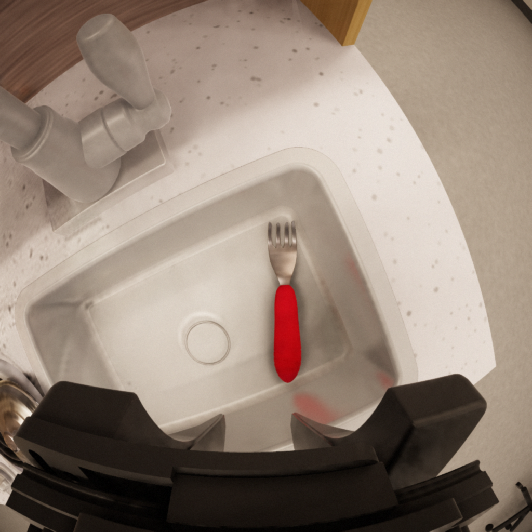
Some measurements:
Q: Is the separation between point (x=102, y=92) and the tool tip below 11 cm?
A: no
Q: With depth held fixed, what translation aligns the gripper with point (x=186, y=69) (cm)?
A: left by 4.8 cm, up by 20.6 cm
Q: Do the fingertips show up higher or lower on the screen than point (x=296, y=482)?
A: higher
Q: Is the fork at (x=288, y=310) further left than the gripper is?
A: no
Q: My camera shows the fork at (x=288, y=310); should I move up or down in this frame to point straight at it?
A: up
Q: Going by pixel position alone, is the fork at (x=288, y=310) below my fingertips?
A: no
